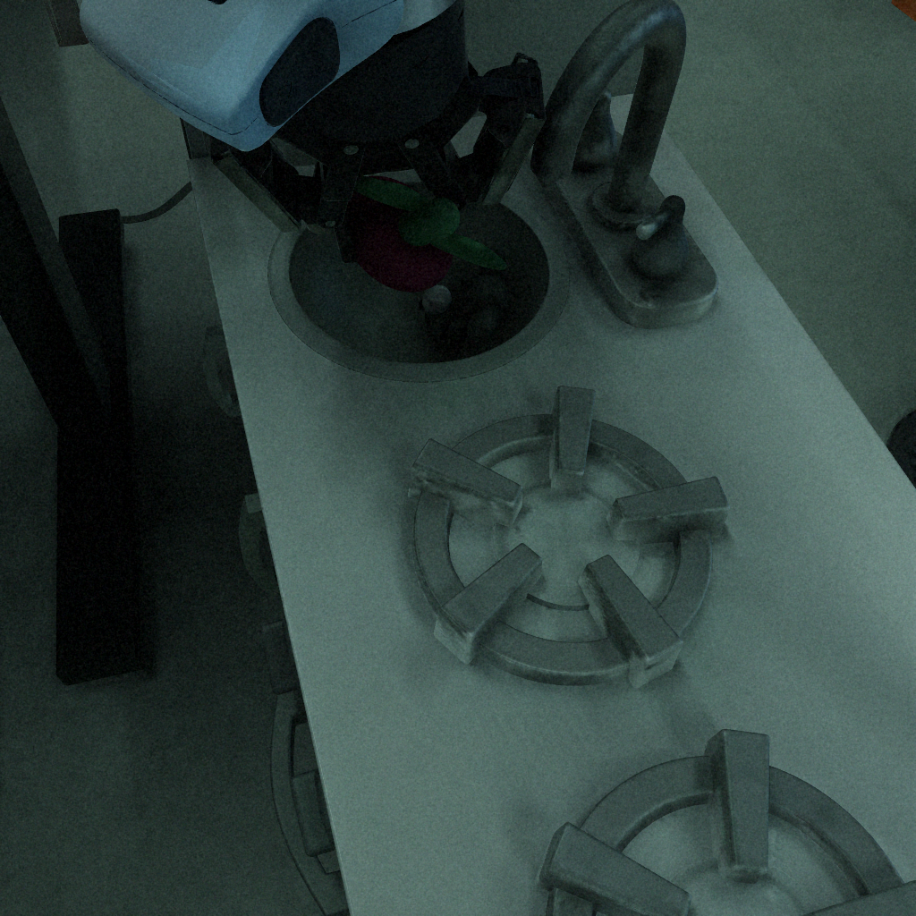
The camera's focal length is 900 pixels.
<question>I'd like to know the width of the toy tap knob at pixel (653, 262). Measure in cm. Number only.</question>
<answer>2.6</answer>
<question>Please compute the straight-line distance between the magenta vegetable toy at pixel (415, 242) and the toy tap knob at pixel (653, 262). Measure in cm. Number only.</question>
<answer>12.9</answer>
